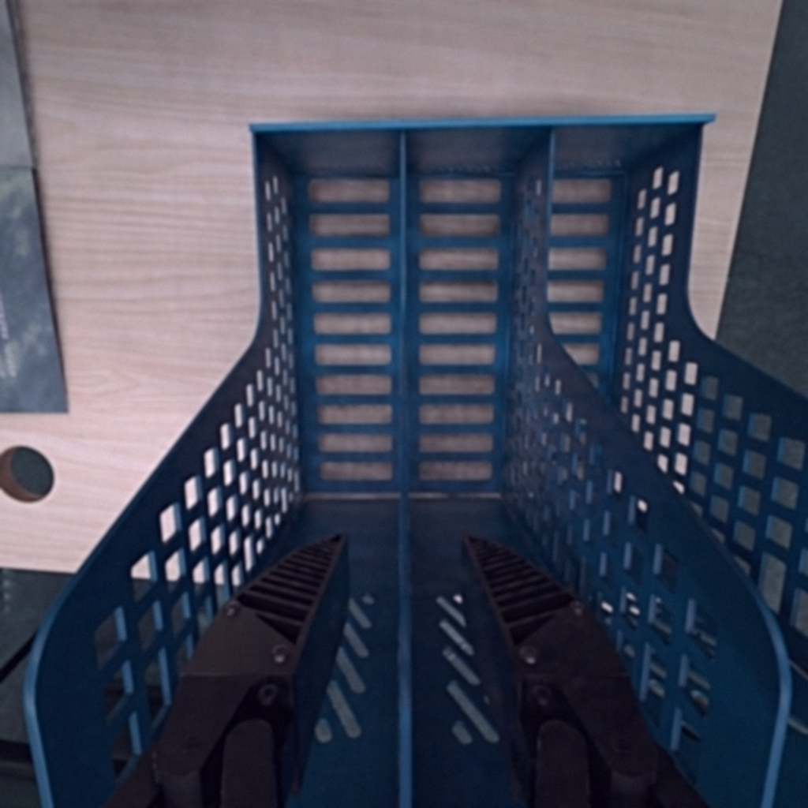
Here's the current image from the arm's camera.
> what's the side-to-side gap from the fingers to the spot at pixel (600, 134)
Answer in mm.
113 mm right
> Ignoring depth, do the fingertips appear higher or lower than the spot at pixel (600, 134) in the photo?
lower
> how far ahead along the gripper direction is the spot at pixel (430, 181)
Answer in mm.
~224 mm
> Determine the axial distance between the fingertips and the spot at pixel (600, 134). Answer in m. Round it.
~0.15 m
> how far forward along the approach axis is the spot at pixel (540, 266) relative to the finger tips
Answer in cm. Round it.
~14 cm
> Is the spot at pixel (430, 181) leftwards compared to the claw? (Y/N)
N
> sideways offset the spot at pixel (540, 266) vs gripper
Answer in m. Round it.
0.08 m right
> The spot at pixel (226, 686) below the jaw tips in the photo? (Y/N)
Y
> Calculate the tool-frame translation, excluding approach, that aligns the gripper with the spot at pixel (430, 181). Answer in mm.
19 mm right / 184 mm up
